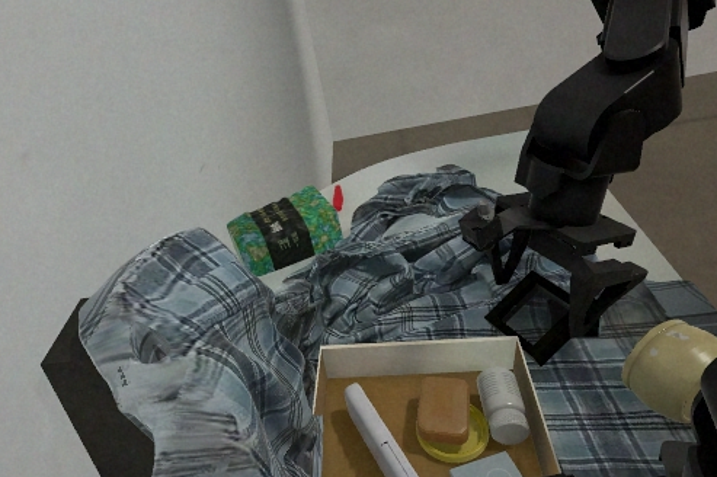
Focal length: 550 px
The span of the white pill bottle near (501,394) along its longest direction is 64 millimeters.
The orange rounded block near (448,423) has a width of 43 millimeters.
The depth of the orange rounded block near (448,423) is 457 millimeters.
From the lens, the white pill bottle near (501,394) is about 461 millimeters away.
